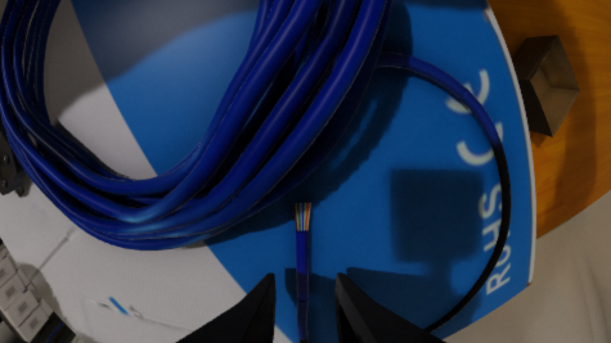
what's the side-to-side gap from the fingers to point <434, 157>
2.3 inches right.
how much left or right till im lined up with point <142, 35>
Roughly 2.8 inches left for point <142, 35>.
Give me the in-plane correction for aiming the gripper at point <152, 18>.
2.6 inches left and 4.7 inches up to line up with point <152, 18>.
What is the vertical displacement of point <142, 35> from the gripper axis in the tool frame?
4.4 inches up relative to the gripper axis.
